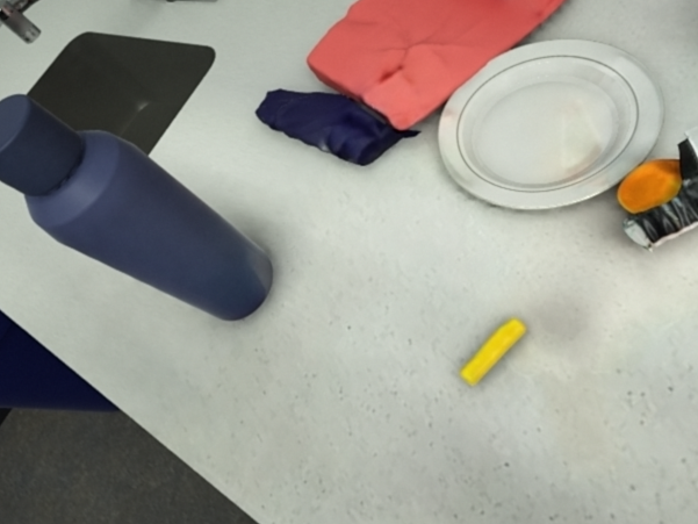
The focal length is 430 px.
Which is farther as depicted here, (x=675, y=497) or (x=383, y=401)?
(x=383, y=401)

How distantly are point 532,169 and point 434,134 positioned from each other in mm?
94

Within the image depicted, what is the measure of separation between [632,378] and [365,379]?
170mm

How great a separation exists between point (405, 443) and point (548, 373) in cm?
10.2

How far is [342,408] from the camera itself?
304 mm

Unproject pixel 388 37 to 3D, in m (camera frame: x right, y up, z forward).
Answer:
(0.039, 0.204, 0.406)

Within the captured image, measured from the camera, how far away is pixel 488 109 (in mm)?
363

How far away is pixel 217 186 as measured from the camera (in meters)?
0.458

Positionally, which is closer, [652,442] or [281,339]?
[652,442]

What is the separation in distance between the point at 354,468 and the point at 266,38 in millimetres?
489

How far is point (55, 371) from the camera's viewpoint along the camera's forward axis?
119.2 centimetres

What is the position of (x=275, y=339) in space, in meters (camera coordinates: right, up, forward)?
(-0.057, -0.064, 0.351)

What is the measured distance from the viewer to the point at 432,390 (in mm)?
285

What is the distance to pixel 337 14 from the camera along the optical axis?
507 millimetres

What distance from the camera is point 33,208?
24.4 cm

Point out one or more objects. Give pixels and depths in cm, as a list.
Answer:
- pink cloth (453, 15): 39.5 cm
- dark blue cloth (319, 129): 40.8 cm
- white plate (580, 120): 32.6 cm
- blue water bottle (141, 209): 25.7 cm

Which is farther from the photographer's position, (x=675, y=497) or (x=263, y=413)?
(x=263, y=413)

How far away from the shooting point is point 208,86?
54.3cm
